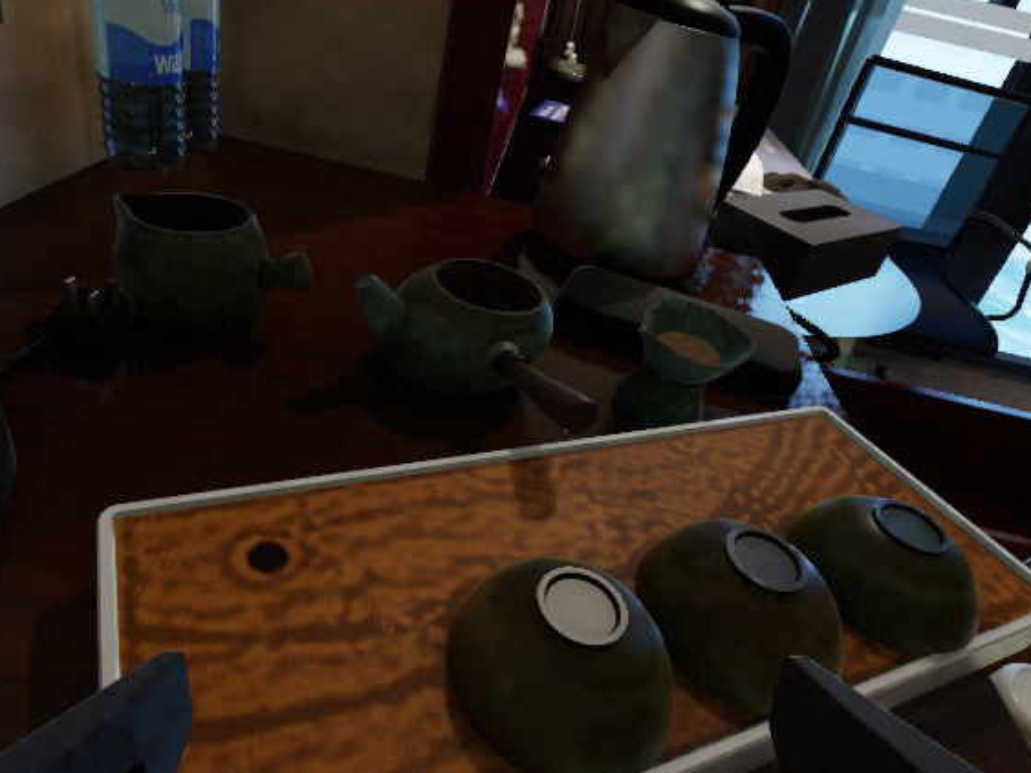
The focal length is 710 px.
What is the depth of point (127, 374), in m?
0.372
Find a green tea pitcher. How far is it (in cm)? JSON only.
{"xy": [218, 259], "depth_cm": 38.3}
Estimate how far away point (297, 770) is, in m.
0.198
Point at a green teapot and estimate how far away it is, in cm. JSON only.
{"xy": [469, 319], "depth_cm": 38.1}
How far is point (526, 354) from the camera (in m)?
0.394
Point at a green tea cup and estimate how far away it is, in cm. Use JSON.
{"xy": [564, 678], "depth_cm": 21.0}
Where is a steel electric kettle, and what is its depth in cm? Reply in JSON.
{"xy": [599, 191], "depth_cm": 55.4}
